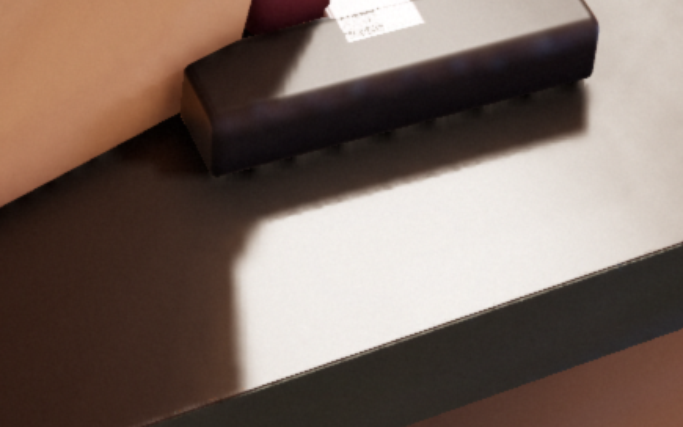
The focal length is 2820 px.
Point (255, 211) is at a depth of 39.8 cm.
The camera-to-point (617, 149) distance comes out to 41.0 cm.
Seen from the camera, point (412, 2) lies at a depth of 41.0 cm.
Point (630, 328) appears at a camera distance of 40.9 cm.
